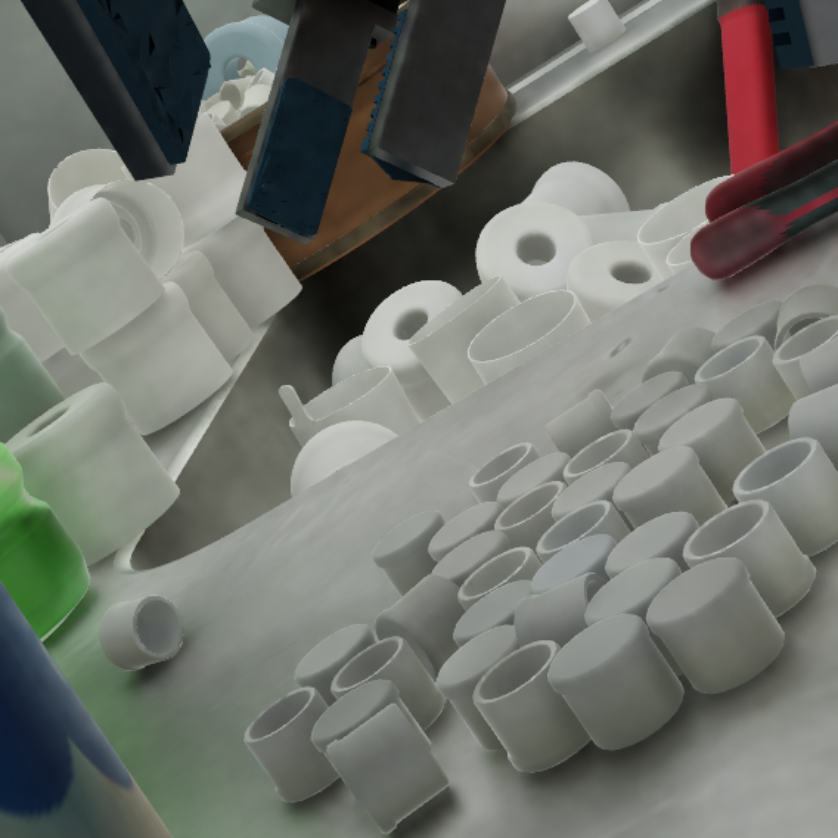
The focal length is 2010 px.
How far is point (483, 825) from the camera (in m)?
0.37
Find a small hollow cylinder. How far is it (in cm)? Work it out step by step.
Pixel: (145, 618)
Edge pixels: (100, 643), (182, 623)
Size in the image = √((182 − 100)² + (643 − 623)²) = 84 px
Physical size ≈ 2.5 cm
Distance from the camera = focal length × physical size / size in the image = 2010 × 2.5 / 84 = 59.8 cm
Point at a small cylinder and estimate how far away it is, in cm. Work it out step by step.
Pixel: (601, 682)
Edge pixels: (582, 631), (651, 734)
Size in the image = √((651 − 582)² + (734 − 631)²) = 124 px
Physical size ≈ 2.4 cm
Distance from the camera = focal length × physical size / size in the image = 2010 × 2.4 / 124 = 38.9 cm
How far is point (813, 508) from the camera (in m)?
0.39
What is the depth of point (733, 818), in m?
0.32
